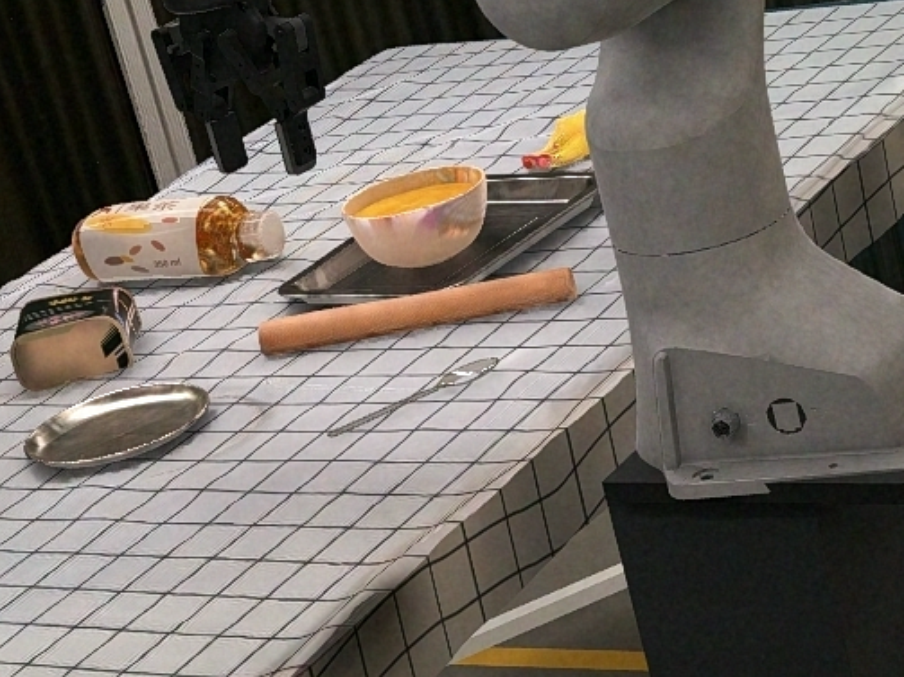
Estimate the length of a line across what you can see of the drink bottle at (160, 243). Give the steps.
Actual span ≈ 6.6 cm
Edges: (158, 199), (162, 277)
Span in the image = √((162 − 158)² + (277 − 199)²) = 78 px
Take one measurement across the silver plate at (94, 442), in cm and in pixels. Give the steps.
Actual span ≈ 13.9 cm
Edges: (26, 456), (208, 395)
Span in the image = √((208 − 26)² + (456 − 395)²) = 192 px
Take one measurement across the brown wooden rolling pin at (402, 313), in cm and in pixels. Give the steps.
Actual span ≈ 24.2 cm
Edges: (258, 339), (574, 283)
Span in the image = √((574 − 258)² + (339 − 283)²) = 321 px
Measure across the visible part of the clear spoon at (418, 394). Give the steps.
Actual span ≈ 13.5 cm
Edges: (327, 434), (499, 360)
Span in the image = √((499 − 327)² + (434 − 360)²) = 187 px
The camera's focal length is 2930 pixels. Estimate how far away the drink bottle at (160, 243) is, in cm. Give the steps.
Depth = focal length × actual span ÷ span in the image = 2930 × 6.6 ÷ 78 = 247.9 cm
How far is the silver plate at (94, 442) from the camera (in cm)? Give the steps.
Depth = focal length × actual span ÷ span in the image = 2930 × 13.9 ÷ 192 = 212.1 cm
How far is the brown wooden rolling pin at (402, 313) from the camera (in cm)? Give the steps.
Depth = focal length × actual span ÷ span in the image = 2930 × 24.2 ÷ 321 = 220.9 cm
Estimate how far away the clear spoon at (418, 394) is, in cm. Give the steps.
Depth = focal length × actual span ÷ span in the image = 2930 × 13.5 ÷ 187 = 211.5 cm
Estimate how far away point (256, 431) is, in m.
2.055
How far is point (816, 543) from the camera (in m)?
1.729
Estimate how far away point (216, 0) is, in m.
1.878
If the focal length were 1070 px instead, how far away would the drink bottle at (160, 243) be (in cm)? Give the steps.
Depth = focal length × actual span ÷ span in the image = 1070 × 6.6 ÷ 78 = 90.5 cm
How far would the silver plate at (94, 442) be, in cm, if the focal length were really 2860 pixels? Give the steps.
Depth = focal length × actual span ÷ span in the image = 2860 × 13.9 ÷ 192 = 207.1 cm
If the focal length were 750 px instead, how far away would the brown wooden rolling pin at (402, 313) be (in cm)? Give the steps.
Depth = focal length × actual span ÷ span in the image = 750 × 24.2 ÷ 321 = 56.5 cm
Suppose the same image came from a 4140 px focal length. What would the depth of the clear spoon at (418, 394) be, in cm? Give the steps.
Depth = focal length × actual span ÷ span in the image = 4140 × 13.5 ÷ 187 = 298.9 cm
